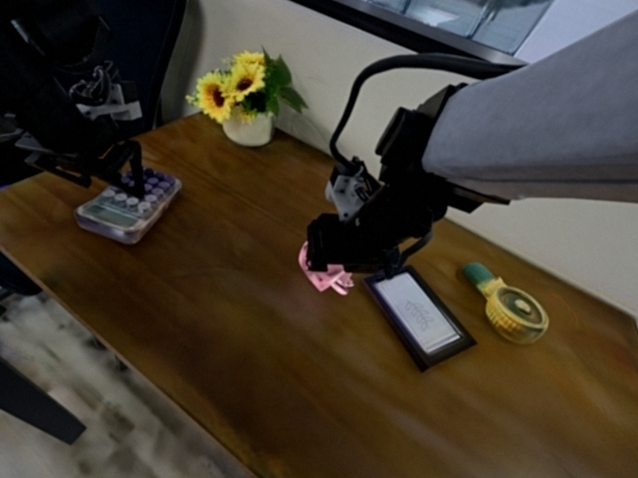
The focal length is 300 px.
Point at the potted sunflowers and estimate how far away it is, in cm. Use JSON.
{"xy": [247, 108], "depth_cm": 64.1}
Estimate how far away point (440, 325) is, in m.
0.459
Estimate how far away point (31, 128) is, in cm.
30.4
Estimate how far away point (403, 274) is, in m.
0.514
